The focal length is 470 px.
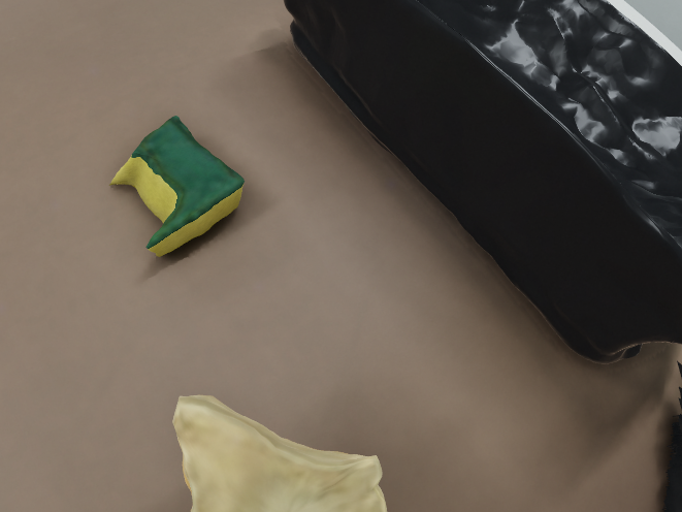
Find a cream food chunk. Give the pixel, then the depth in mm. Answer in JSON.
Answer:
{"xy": [302, 507], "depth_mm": 115}

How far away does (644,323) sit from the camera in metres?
0.207

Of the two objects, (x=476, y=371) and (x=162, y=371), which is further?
(x=476, y=371)

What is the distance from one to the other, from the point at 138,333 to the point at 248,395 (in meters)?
0.058

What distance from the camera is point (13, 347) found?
18.0cm

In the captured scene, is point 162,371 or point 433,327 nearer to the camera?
point 162,371

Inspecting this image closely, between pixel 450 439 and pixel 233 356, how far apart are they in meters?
0.112

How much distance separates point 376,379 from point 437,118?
141mm

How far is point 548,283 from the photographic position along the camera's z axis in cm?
24.4

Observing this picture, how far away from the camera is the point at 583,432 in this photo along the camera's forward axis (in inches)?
9.27

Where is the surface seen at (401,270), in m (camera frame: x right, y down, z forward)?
(0.034, 0.008, 0.258)

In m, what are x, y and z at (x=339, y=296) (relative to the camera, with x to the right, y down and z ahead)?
(0.000, 0.021, 0.240)

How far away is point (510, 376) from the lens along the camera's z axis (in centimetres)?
24.2

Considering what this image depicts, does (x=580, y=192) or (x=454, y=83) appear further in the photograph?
(x=454, y=83)

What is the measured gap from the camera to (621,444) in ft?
0.777

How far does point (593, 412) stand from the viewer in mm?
243

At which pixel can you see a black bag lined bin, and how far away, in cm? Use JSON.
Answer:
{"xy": [515, 66], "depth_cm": 34.7}

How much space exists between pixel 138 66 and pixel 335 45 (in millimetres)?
138

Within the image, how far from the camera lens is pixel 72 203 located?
0.224m
